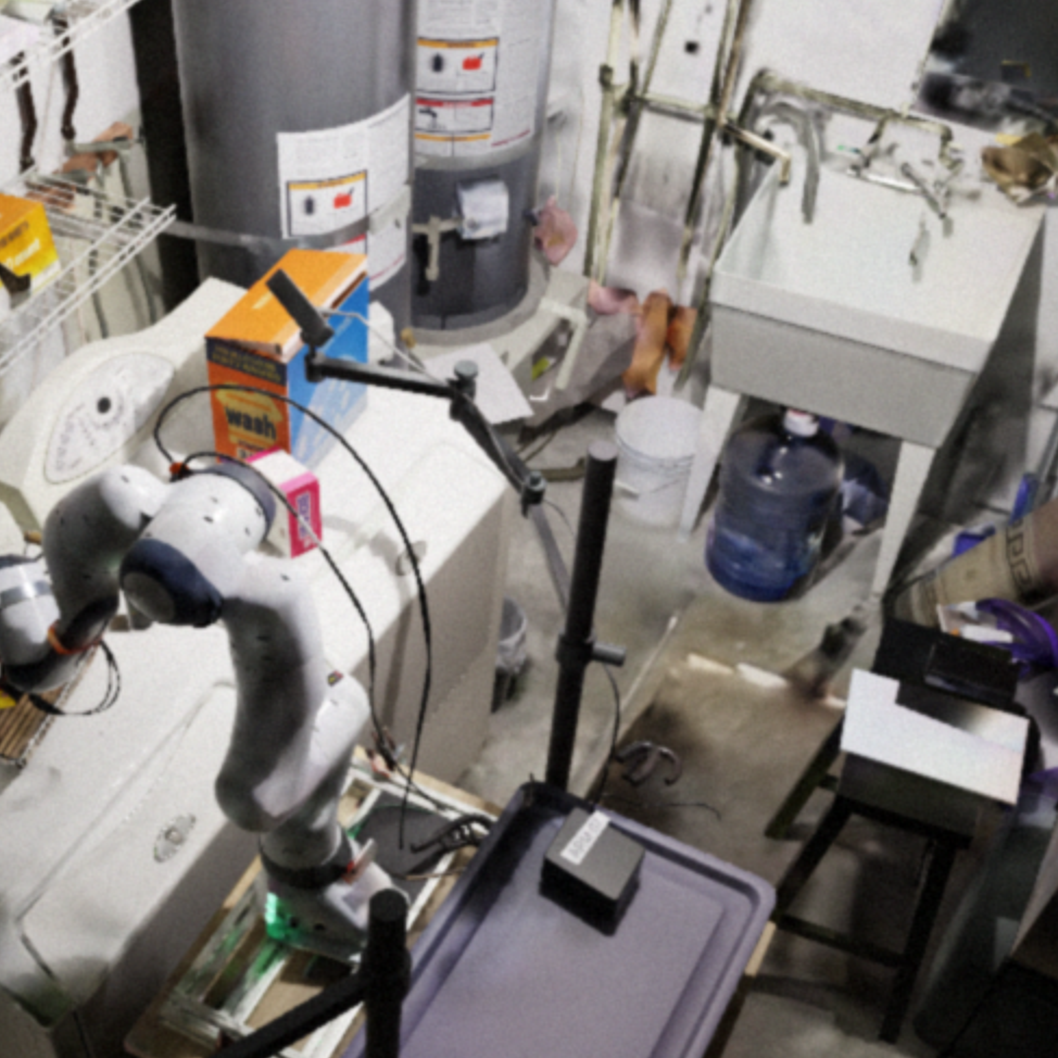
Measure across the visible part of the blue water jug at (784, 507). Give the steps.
True size ≈ 26.0 cm
Opposite edges: (719, 489), (827, 519)
Apparent size = √((827 - 719)² + (519 - 489)²) = 112 px
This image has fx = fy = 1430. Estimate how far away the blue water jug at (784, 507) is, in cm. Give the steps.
Distance from the camera = focal length × true size / apparent size = 1430 × 26.0 / 112 = 332.0 cm
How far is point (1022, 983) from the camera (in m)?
2.526
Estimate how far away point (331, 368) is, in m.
2.134
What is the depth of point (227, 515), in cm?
158.2
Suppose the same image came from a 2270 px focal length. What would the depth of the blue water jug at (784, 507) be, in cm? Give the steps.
Distance from the camera = focal length × true size / apparent size = 2270 × 26.0 / 112 = 527.0 cm
